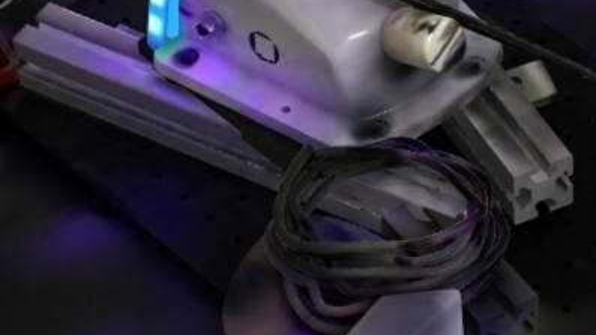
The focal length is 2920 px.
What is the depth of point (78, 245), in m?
1.762
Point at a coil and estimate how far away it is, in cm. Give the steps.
Location: (476, 190)
Edge pixels: (267, 256), (496, 194)
Span in pixels = sqrt((496 - 267)^2 + (256 - 194)^2) = 237 px
True span ≈ 13.5 cm
Depth = focal length * true span / span in pixels = 2920 * 13.5 / 237 = 166.3 cm
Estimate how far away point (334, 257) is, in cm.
163.1
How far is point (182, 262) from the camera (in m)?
1.736
